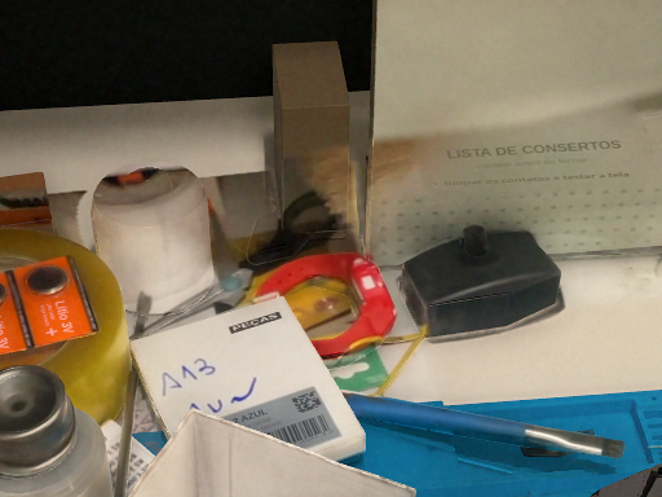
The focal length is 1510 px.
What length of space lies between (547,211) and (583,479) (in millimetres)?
163

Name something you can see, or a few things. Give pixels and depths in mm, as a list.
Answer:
- black block (501, 272): 749 mm
- blue handled brush (422, 416): 675 mm
- white jar (148, 229): 724 mm
- small brown carton (307, 205): 780 mm

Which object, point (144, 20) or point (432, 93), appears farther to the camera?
point (144, 20)

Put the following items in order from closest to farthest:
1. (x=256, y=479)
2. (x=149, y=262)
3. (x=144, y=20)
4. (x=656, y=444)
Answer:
1. (x=256, y=479)
2. (x=656, y=444)
3. (x=149, y=262)
4. (x=144, y=20)

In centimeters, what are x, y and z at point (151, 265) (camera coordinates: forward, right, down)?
(73.6, -8.7, 0.9)

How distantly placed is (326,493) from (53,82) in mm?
396

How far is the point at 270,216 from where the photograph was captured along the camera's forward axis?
0.80 m

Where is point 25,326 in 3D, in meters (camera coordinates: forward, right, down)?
(0.689, -0.140, 0.036)

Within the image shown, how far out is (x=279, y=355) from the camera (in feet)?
2.30

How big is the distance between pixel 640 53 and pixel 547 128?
0.191ft

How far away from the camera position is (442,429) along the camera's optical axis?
0.67 m

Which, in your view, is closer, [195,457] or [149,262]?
[195,457]

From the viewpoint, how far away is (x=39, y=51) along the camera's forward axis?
863mm

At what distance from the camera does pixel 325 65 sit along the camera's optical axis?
76.6 centimetres

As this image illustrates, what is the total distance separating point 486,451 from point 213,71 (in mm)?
312

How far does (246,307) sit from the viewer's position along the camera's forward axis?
73.3cm

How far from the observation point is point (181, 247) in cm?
73.6

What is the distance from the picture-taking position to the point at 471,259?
0.76 metres
